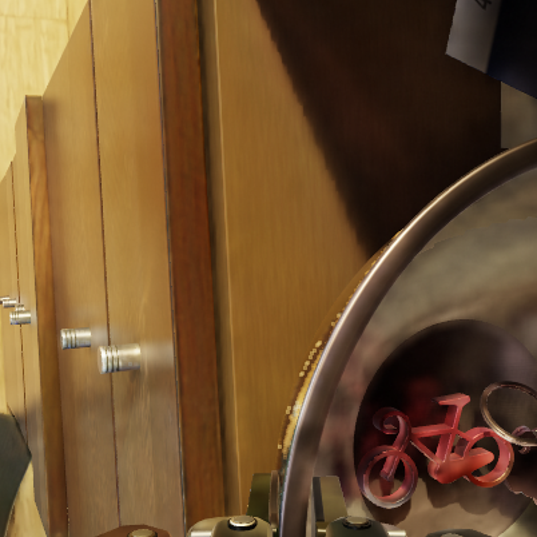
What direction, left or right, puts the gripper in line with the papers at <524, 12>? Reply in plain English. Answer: Relative to the end effector, the papers at <524, 12> falls on the right.
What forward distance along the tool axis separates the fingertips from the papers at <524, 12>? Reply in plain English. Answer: To be level with the papers at <524, 12>, the gripper must still advance 4.7 in.
